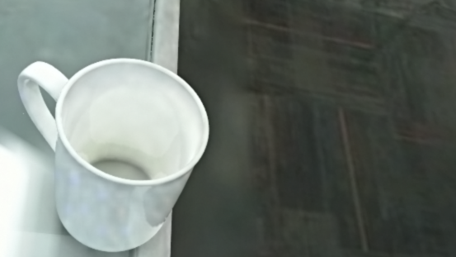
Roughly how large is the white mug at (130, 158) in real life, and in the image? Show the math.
Actual size ≈ 12.2 cm
Edge pixels: (99, 62), (155, 234)
Size in the image = √((155 - 99)² + (234 - 62)²) = 181 px
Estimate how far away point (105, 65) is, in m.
0.314
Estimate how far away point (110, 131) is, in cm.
37.6
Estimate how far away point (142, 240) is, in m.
0.362
